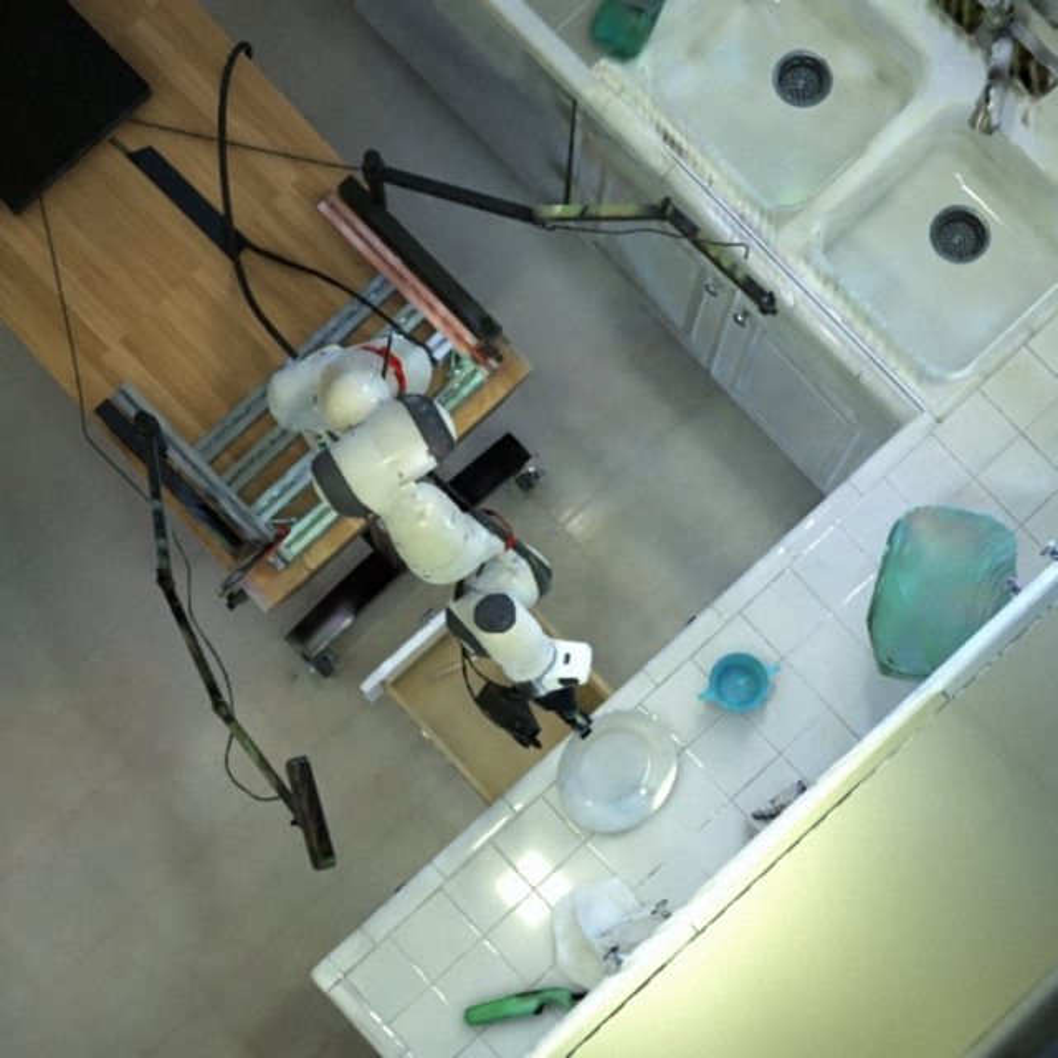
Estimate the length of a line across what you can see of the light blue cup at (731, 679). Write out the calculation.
Real size ≈ 9.7 cm
Opposite edges: (710, 671), (766, 692)
Size in pixels = √((766 - 710)² + (692 - 671)²) = 60 px
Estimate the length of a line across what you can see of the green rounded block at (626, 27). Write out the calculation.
Real size ≈ 9.6 cm
Opposite edges: (593, 18), (647, 33)
Size in pixels = √((647 - 593)² + (33 - 18)²) = 56 px
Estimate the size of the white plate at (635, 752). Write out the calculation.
Real size ≈ 21.1 cm
Opposite edges: (570, 816), (662, 724)
Size in pixels = √((662 - 570)² + (816 - 724)²) = 130 px
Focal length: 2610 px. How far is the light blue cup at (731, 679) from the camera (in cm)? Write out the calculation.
Depth = focal length × real size / size in pixels = 2610 × 9.7 / 60 = 421.9 cm
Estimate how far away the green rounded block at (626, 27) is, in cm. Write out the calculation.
Depth = focal length × real size / size in pixels = 2610 × 9.6 / 56 = 447.4 cm
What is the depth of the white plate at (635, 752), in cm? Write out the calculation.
Depth = focal length × real size / size in pixels = 2610 × 21.1 / 130 = 423.6 cm
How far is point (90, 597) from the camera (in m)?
5.258
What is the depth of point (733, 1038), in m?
2.842
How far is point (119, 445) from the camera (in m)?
4.407
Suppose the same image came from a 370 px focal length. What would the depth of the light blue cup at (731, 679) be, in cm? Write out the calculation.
Depth = focal length × real size / size in pixels = 370 × 9.7 / 60 = 59.8 cm
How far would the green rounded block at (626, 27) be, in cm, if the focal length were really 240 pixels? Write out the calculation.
Depth = focal length × real size / size in pixels = 240 × 9.6 / 56 = 41.1 cm
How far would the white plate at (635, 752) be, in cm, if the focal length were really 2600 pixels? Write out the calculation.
Depth = focal length × real size / size in pixels = 2600 × 21.1 / 130 = 422.0 cm
